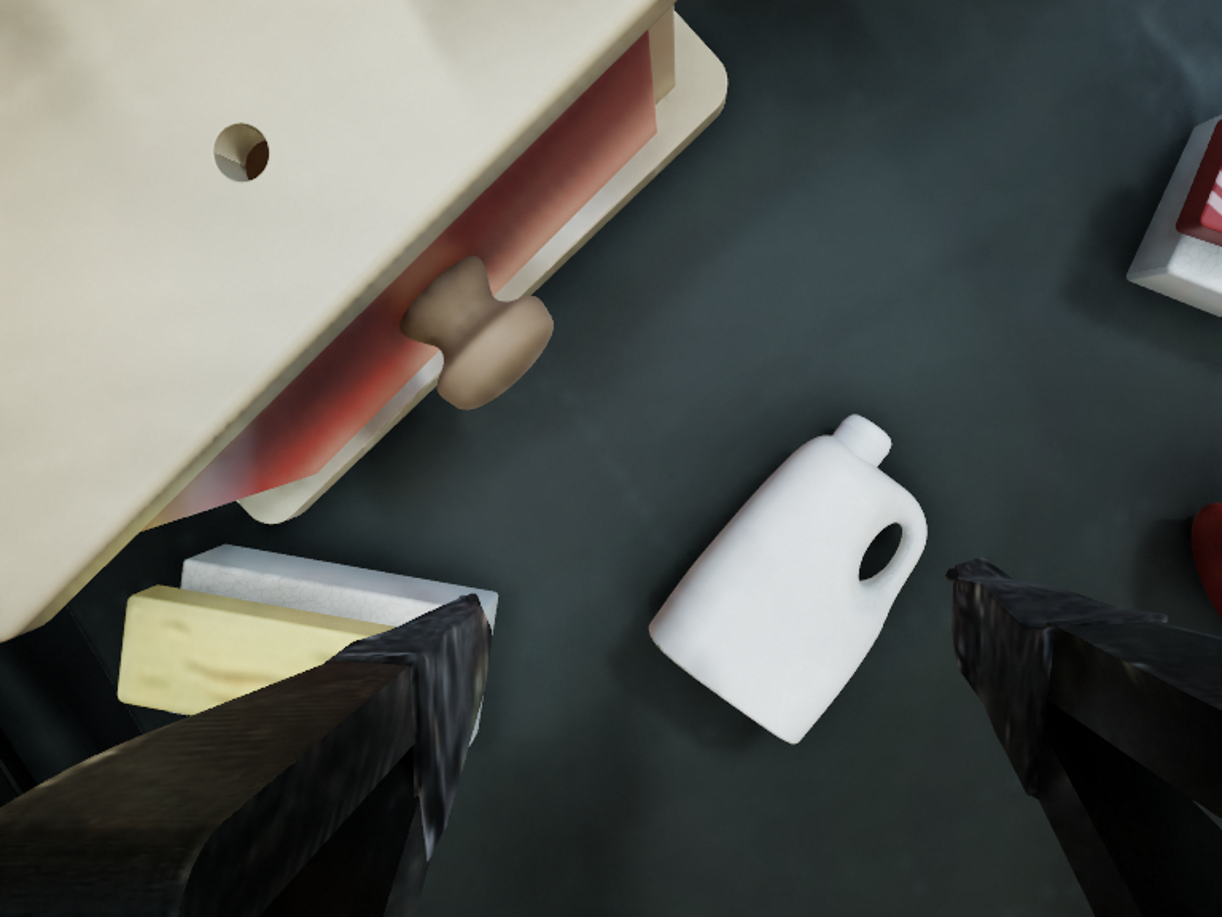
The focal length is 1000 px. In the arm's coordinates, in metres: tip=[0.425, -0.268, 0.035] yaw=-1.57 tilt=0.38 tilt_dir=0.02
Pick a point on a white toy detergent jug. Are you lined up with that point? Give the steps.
White toy detergent jug: at (790, 573)
Spot straight below the gripper: (700, 502)
Error right in the picture ≈ 0.018 m
Error up in the picture ≈ -0.013 m
Picture right, in the arm's axes = (cos(yaw), sin(yaw)) = (cos(-1.57), sin(-1.57)) = (0.001, -1.000)
Picture up, in the arm's axes = (-sin(yaw), cos(yaw)) = (1.000, 0.001)
Move = error right × picture right + error up × picture up = 0.018 × (0.001, -1.000) + (-0.013) × (1.000, 0.001) = (-0.013, -0.018) m
Goal = tip + move = (0.425, -0.268) + (-0.013, -0.018) = (0.412, -0.286) m
Distance to move = √((-0.013)² + (-0.018)²) = 0.022 m
Lined up (within 0.02 m)? 0.022 ≥ 0.02, so no
